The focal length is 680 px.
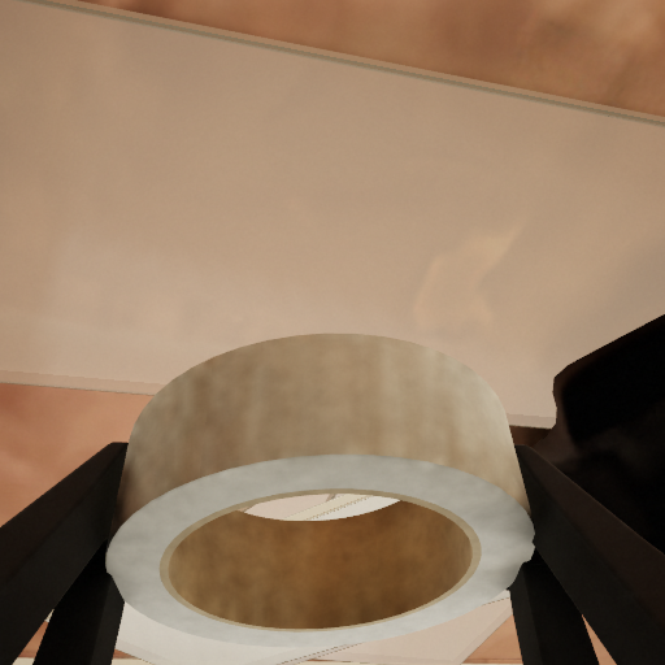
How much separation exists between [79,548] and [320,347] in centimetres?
4.0

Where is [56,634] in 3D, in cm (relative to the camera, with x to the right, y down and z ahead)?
(-3.8, 4.1, 9.3)

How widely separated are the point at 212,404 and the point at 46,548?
0.084 ft

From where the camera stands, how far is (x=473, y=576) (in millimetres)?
102

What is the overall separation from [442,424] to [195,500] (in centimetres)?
3.2

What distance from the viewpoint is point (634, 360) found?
0.150 m

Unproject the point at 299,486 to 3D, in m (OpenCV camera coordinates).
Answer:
(-0.004, 0.019, 0.083)

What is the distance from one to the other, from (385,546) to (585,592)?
4.7 centimetres

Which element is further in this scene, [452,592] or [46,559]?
[452,592]

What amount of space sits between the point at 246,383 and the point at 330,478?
17 millimetres

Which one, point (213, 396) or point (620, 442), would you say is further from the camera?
point (620, 442)

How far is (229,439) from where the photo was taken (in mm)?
83

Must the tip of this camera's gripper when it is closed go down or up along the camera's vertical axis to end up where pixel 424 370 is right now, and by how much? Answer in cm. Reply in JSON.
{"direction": "up", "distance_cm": 1.8}

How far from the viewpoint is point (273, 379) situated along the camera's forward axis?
0.288ft

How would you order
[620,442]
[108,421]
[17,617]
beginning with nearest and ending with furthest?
[17,617], [620,442], [108,421]

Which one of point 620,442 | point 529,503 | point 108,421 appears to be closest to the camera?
point 529,503

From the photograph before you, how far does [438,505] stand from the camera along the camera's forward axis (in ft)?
0.287

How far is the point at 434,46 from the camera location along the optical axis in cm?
11.3

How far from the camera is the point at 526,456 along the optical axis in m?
0.101

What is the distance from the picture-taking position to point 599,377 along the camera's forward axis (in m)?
0.154

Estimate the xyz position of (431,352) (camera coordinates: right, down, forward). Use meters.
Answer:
(0.014, 0.003, 0.094)

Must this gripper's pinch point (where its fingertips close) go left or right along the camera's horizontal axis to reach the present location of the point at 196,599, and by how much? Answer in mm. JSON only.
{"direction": "left", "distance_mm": 19}

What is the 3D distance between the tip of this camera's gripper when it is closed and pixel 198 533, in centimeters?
2.3

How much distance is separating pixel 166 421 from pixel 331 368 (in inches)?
0.95

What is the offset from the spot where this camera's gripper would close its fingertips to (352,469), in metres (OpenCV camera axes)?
(0.004, -0.006, -0.029)

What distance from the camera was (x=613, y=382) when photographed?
0.154 metres
